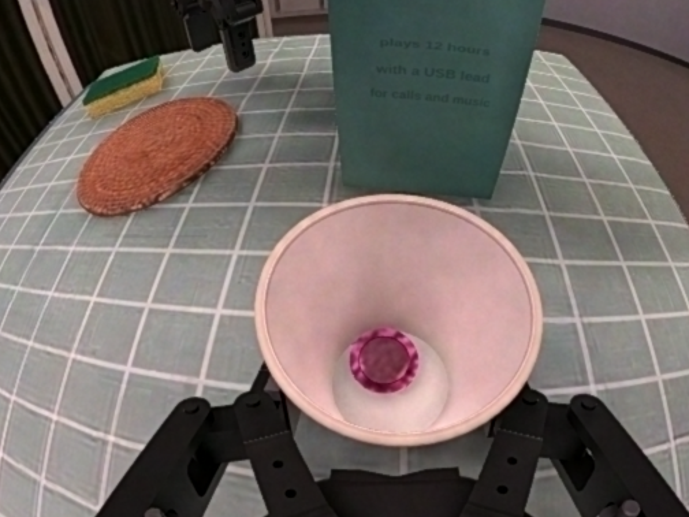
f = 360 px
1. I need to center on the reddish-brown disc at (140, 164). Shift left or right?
left
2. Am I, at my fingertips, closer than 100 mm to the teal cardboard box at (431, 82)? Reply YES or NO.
NO
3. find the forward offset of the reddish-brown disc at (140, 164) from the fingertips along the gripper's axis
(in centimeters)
13.0 cm
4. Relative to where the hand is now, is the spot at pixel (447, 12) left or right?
right
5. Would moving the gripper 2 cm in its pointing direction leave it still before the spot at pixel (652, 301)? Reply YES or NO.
YES
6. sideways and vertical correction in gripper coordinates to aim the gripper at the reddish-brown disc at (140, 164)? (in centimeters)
left: 19.6 cm and up: 7.7 cm
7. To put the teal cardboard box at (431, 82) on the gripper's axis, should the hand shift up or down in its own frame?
up
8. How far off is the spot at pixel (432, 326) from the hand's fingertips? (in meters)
0.023 m
